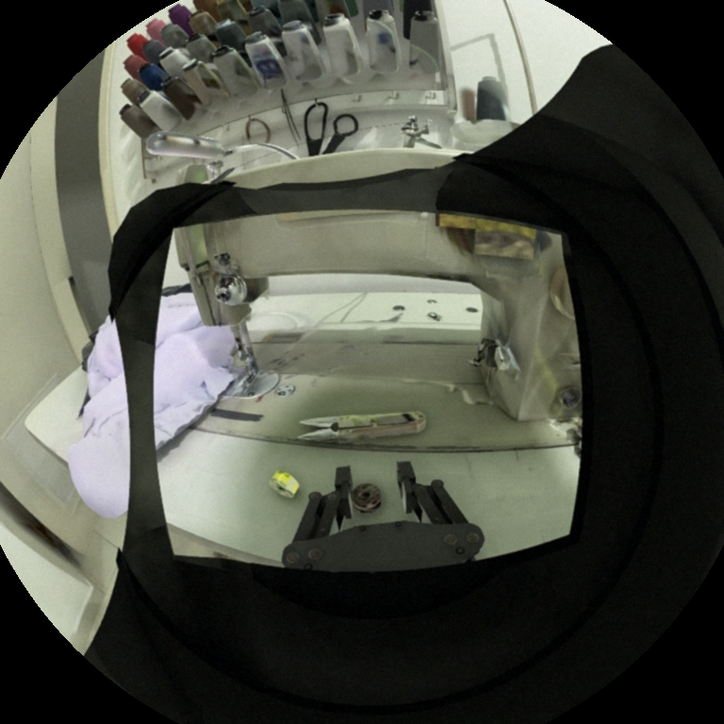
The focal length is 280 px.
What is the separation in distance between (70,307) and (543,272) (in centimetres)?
167.1

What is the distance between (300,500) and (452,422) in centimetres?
14.6

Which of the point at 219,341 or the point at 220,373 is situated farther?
the point at 219,341

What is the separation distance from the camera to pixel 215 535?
0.153 m

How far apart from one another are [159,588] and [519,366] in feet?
0.833

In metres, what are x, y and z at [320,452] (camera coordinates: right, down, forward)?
(-0.034, 0.075, 0.224)

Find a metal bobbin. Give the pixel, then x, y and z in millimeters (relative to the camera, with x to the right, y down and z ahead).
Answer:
[372,500], at (7, 93, 173)

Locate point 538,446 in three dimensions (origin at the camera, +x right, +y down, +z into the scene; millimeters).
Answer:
(155, 74, 203)

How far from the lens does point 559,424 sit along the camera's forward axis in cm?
21.9

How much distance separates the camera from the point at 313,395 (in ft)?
0.945

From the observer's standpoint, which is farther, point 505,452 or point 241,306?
point 241,306

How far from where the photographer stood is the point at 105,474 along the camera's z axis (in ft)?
0.480

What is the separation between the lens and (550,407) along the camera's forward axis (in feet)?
0.723

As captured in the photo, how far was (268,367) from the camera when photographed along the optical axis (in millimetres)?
341

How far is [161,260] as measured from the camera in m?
0.013

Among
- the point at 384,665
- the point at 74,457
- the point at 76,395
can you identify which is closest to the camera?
the point at 384,665

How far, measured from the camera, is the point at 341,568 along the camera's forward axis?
0.305 feet

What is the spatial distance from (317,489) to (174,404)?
17.3 centimetres

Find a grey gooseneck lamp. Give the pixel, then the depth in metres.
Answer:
(185, 149), 0.162 metres

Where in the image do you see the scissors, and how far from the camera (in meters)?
[315, 144], 0.395 meters
